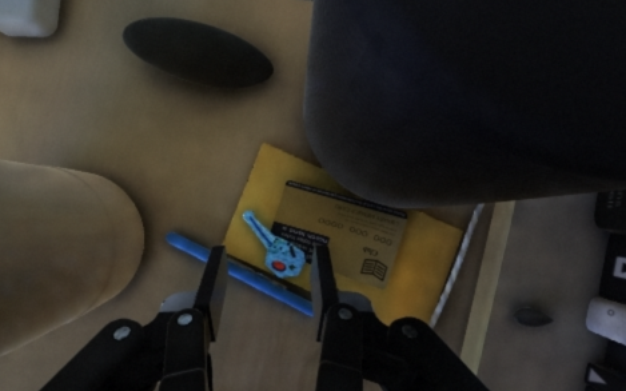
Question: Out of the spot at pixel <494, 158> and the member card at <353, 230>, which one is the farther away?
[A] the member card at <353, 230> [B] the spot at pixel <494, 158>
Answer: [A] the member card at <353, 230>

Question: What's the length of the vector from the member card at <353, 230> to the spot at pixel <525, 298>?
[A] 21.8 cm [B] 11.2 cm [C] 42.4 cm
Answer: [B] 11.2 cm

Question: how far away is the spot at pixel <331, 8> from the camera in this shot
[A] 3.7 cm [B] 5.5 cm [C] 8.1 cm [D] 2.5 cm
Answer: [C] 8.1 cm

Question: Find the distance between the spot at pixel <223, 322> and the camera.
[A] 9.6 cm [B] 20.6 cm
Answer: [B] 20.6 cm

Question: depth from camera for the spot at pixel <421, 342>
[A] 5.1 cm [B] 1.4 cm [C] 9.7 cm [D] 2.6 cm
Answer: [C] 9.7 cm

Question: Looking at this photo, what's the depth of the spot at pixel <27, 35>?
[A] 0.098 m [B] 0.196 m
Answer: [B] 0.196 m

